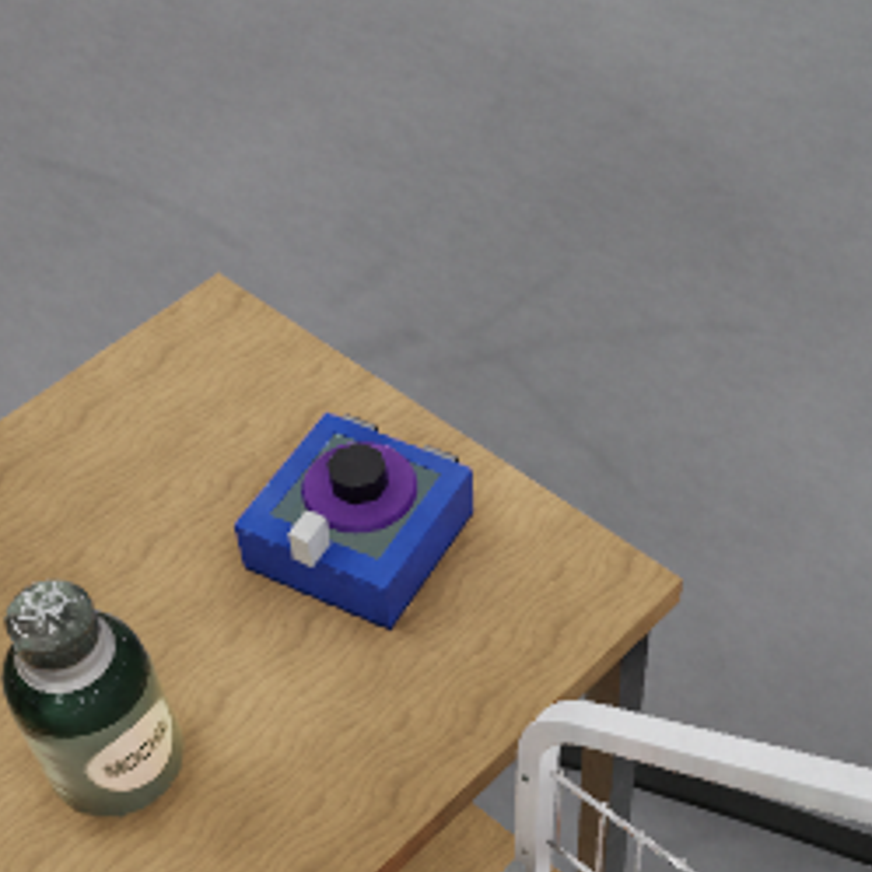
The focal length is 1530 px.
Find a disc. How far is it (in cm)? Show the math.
Location: (344, 474)
Edges: (301, 486), (416, 486)
Span in pixels = 416 - 301 = 115 px
Physical span: about 6.2 cm
Distance from the camera = focal length * physical span / span in pixels = 1530 * 6.2 / 115 = 82.5 cm
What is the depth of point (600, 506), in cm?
208.8
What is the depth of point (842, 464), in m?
2.127
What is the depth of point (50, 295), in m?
2.343
